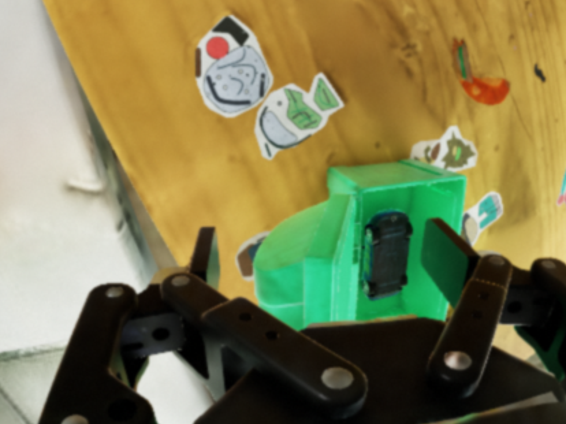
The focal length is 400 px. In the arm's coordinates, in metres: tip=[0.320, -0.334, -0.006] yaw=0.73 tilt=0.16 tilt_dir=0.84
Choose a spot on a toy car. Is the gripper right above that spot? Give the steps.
Toy car: at (390, 267)
Where the gripper would land: (317, 228)
Offset right in the image ≈ 0.082 m
Offset up in the image ≈ -0.071 m
Image right, in the arm's axes = (cos(yaw), sin(yaw)) = (cos(0.73), sin(0.73)) = (0.745, 0.667)
Image up, in the arm's axes = (-sin(yaw), cos(yaw)) = (-0.667, 0.745)
Move = offset right × image right + offset up × image up = 0.082 × (0.745, 0.667) + (-0.071) × (-0.667, 0.745) = (0.108, 0.002) m
New position = tip + move = (0.320, -0.334) + (0.108, 0.002) = (0.428, -0.332) m
Distance to move = √(0.108² + 0.002²) = 0.108 m
Lined up (within 0.02 m)? 0.108 ≥ 0.02, so no
